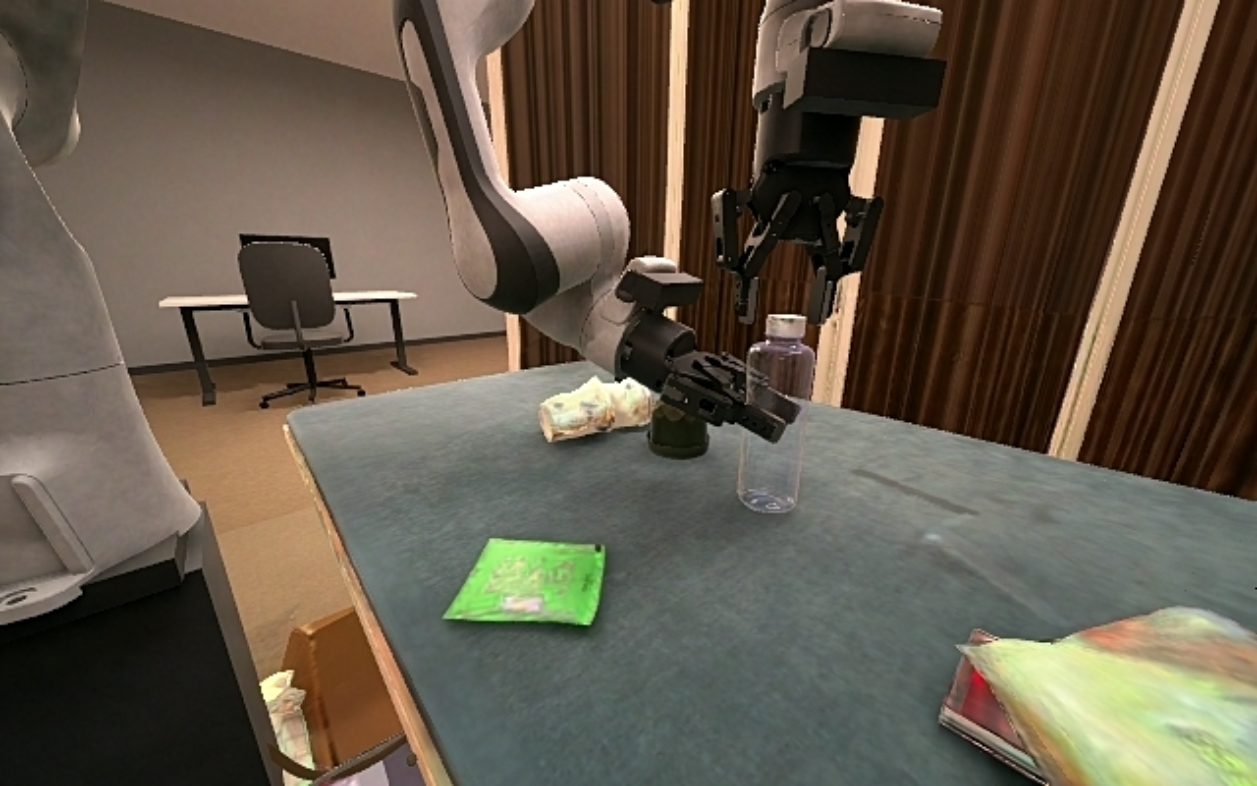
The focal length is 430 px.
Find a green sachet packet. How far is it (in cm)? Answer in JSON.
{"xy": [556, 588], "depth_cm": 31.0}
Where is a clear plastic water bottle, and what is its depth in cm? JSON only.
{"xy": [772, 468], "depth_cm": 37.9}
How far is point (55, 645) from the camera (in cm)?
29.6
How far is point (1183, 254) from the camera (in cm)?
74.9
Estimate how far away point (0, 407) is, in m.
0.270
